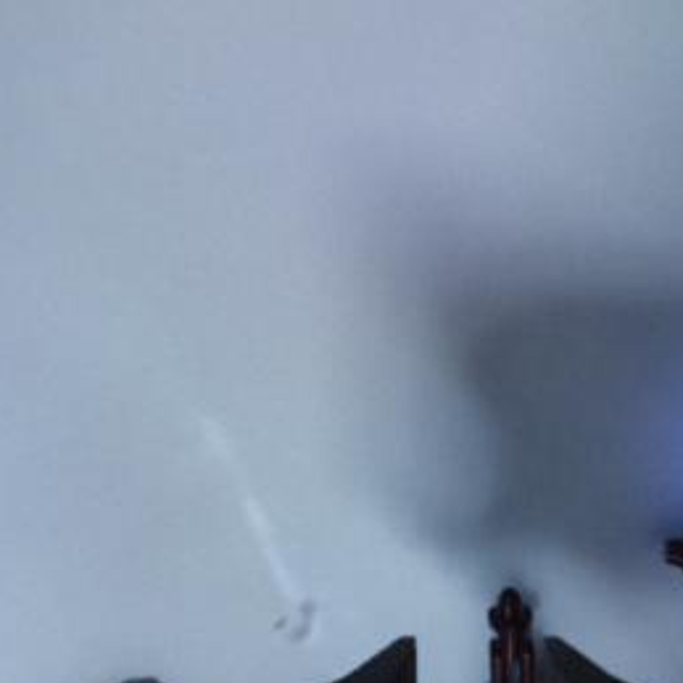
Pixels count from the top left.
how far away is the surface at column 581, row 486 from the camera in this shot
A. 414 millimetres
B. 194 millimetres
B.
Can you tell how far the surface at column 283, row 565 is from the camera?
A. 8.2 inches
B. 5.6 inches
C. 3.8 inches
A.
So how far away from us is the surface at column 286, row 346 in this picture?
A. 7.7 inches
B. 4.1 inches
A.
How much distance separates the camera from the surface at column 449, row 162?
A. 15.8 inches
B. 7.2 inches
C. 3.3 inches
B.
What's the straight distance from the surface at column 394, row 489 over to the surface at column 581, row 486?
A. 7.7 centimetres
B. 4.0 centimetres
B.
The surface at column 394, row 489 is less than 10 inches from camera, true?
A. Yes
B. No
A.
